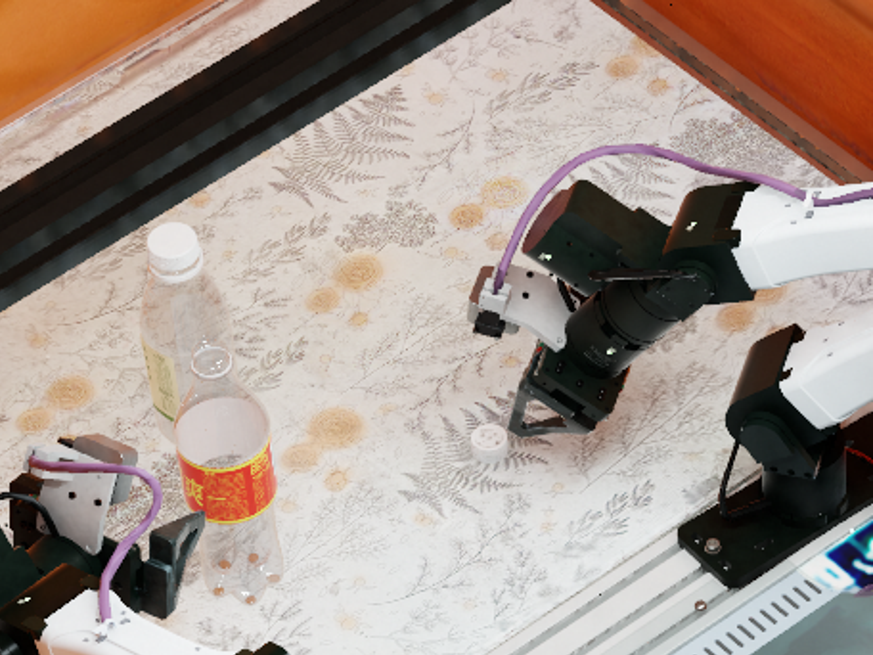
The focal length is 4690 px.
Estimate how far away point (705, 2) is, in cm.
394.4
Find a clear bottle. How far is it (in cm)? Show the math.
Position in the image: (232, 452)
Edges: (180, 476), (275, 464)
Size in pixels = √((275 - 180)² + (476 - 464)²) = 96 px
True size ≈ 7.1 cm
Depth = focal length · true size / size in pixels = 4690 · 7.1 / 96 = 346.9 cm
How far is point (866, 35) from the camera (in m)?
3.759
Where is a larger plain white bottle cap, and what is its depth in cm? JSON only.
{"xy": [173, 244], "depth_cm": 353.5}
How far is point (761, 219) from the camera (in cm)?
334.4
